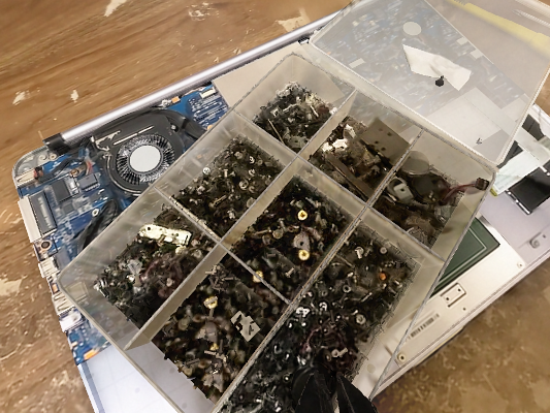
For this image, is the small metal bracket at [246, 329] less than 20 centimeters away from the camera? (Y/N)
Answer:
Y
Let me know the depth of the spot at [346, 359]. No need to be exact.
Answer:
0.13 meters
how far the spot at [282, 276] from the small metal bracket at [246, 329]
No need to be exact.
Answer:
0.03 meters
